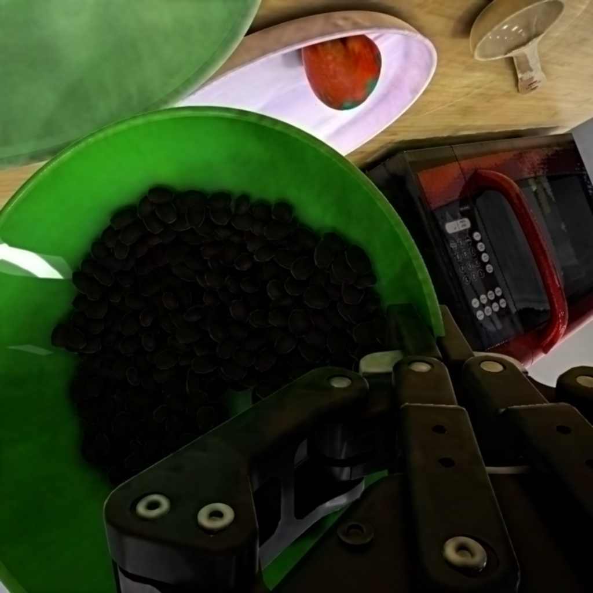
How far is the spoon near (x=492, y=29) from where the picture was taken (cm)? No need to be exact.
38
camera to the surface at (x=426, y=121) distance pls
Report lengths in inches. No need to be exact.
24
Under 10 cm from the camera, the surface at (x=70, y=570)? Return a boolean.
False
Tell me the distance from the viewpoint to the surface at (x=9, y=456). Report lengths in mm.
199
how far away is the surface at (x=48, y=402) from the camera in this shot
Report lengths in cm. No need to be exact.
22
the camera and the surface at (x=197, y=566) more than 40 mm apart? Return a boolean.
True
